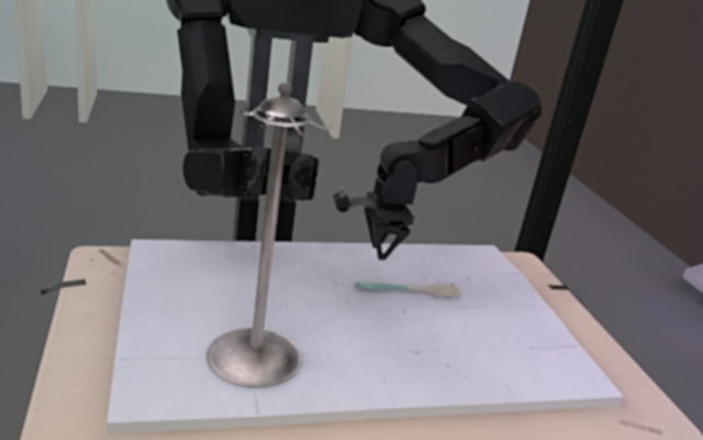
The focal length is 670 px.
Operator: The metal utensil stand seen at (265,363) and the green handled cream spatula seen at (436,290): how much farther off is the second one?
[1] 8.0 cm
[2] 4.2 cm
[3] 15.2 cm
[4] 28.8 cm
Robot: 4
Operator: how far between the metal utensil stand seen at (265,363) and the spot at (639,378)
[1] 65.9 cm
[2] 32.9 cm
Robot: 1
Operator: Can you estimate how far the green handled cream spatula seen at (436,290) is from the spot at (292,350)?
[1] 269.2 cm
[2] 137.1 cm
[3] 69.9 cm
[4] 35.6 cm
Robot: 4
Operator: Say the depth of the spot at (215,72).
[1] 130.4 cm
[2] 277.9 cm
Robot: 1
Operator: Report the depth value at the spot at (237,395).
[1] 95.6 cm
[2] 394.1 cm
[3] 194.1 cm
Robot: 1
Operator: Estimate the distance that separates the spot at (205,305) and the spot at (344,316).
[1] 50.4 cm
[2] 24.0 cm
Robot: 2
